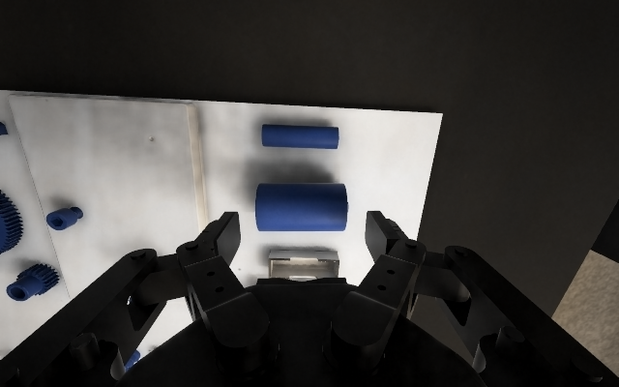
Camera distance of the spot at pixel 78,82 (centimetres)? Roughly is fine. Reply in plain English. From where the picture was taken, the spot at pixel 78,82 is about 17cm away.
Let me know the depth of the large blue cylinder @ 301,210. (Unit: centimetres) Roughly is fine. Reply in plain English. The distance between the lens and the large blue cylinder @ 301,210 is 16cm.
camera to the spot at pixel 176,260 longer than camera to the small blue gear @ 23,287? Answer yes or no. No
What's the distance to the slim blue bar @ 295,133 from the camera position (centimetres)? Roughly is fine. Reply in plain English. By my estimate, the slim blue bar @ 295,133 is 16cm from the camera.
